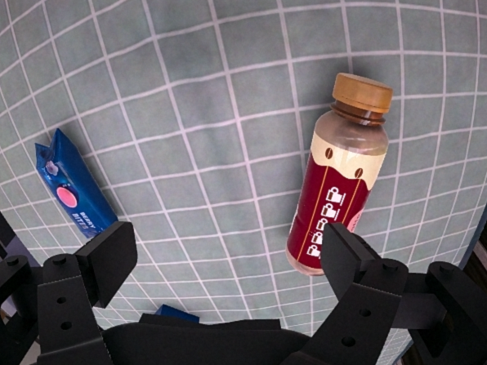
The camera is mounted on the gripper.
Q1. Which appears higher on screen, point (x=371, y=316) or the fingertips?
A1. the fingertips

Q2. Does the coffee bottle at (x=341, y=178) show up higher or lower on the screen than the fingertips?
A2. higher

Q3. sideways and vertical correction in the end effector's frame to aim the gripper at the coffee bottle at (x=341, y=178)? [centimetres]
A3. 7 cm right / 2 cm up

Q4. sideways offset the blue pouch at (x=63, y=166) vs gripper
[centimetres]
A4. 15 cm left

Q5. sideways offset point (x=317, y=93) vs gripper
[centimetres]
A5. 6 cm right

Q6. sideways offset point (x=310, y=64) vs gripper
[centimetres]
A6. 6 cm right

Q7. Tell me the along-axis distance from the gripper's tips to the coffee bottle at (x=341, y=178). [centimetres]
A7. approx. 5 cm

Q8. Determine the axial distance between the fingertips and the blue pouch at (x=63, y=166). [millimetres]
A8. approx. 75 mm

